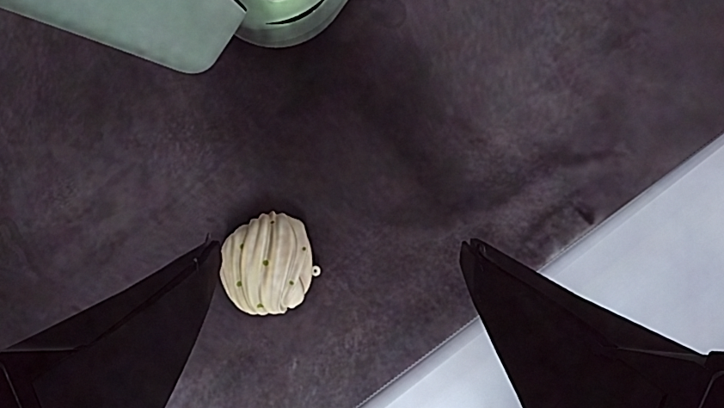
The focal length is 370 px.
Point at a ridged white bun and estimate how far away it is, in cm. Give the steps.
Location: (280, 275)
Endpoints: (251, 220), (284, 312)
Apparent span = sqrt((284 - 251)^2 + (312 - 220)^2) = 98 px
Real span ≈ 5.5 cm
Distance = focal length * real span / apparent span = 370 * 5.5 / 98 = 20.8 cm
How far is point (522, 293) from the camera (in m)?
0.091
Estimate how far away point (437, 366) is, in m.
0.210
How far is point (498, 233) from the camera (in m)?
0.213
